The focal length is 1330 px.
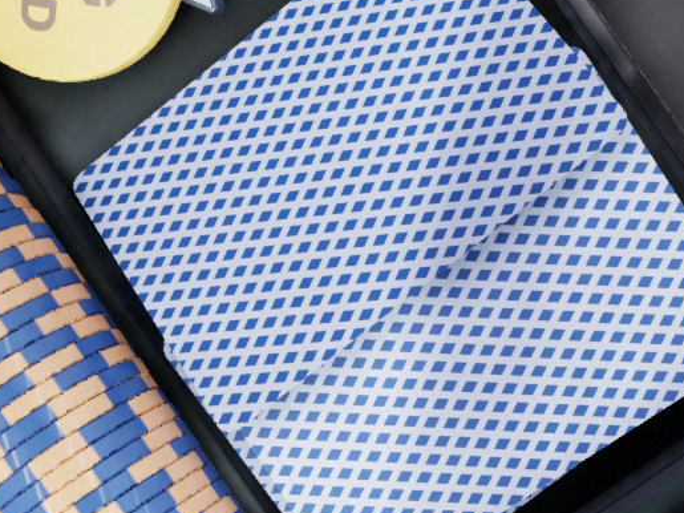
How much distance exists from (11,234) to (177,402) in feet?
0.137

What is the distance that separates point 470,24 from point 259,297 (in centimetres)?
6.2

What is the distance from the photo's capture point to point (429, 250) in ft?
0.752

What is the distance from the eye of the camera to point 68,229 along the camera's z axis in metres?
0.252

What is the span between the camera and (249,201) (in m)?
0.245

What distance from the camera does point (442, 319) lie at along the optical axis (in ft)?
0.778

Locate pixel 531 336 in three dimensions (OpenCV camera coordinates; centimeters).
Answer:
(3.4, 1.4, 23.5)

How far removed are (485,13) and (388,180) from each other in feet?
0.115

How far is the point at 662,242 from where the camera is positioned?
0.760 feet

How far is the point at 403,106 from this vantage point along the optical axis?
0.240 m

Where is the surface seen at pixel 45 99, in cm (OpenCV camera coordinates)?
(-5.7, -3.0, 26.5)

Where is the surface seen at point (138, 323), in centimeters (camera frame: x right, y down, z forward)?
(-3.7, 1.2, 25.1)

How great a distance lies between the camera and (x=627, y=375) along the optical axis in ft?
0.764

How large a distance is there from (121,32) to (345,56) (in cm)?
4.2

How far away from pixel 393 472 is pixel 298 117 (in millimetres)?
67

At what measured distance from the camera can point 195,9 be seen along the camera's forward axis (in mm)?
260

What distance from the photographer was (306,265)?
0.778 feet
